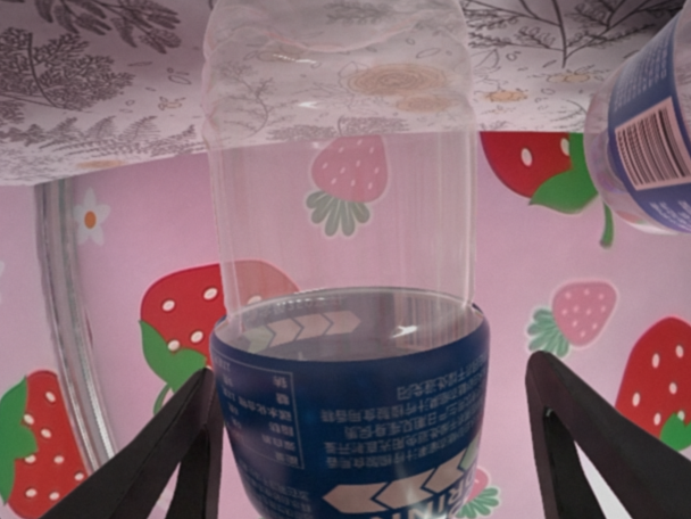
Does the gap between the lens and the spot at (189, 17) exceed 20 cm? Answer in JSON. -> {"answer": false}
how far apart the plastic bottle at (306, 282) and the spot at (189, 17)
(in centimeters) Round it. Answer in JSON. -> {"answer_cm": 7}
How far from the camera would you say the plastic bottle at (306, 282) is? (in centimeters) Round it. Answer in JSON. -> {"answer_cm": 7}
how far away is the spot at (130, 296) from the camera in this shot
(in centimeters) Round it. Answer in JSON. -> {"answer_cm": 38}
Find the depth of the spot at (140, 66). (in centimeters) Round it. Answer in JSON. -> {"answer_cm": 11}
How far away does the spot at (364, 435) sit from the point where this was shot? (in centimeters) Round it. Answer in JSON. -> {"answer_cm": 6}
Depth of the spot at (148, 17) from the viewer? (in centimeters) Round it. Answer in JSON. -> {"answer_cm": 8}
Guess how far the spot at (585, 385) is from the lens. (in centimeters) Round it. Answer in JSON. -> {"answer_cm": 8}
